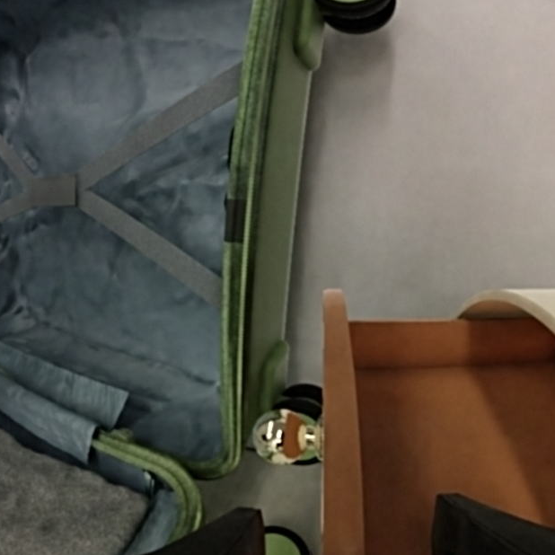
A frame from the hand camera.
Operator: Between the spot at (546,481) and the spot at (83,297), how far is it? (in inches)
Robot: 16.8 in
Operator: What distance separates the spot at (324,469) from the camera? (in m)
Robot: 0.060 m
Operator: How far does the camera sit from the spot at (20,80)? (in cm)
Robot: 33.4 cm
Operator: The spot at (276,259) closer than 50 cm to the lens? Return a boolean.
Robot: True
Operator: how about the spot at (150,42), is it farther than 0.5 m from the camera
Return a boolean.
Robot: False
